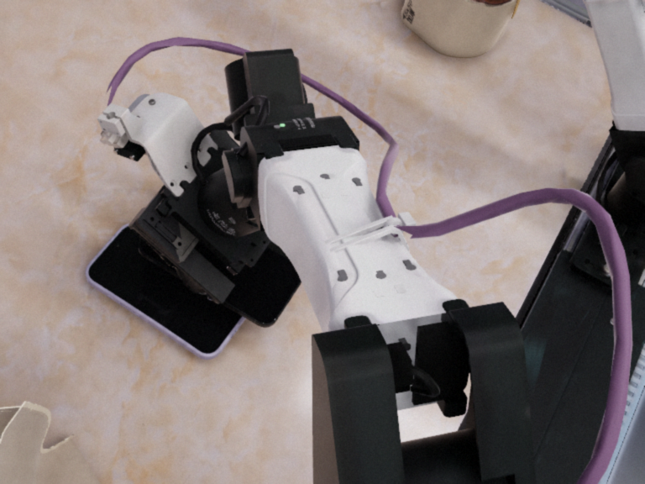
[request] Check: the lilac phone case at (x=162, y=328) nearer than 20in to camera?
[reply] no
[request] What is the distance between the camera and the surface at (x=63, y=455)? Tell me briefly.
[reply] I'd estimate 28.7in.
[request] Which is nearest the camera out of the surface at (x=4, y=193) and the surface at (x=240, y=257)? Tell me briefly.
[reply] the surface at (x=240, y=257)
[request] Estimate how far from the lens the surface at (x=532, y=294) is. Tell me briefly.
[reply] Maybe 35.5in.
